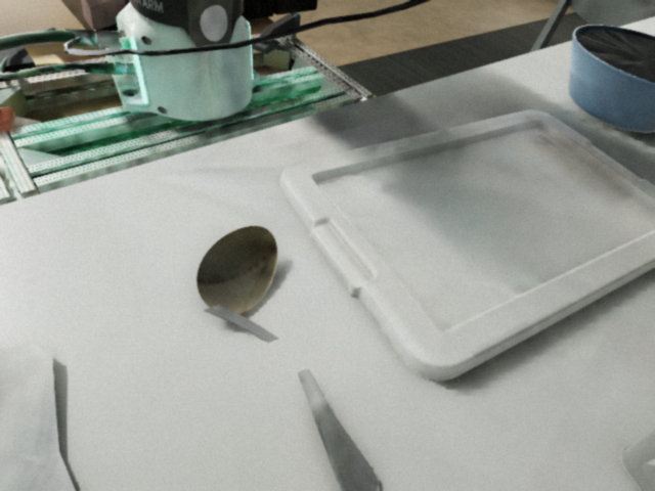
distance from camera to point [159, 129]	564 millimeters
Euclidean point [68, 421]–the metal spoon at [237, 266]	120 millimeters
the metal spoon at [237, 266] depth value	275 millimeters
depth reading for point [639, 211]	389 millimeters
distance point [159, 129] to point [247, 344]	417 millimeters
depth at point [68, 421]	208 millimeters
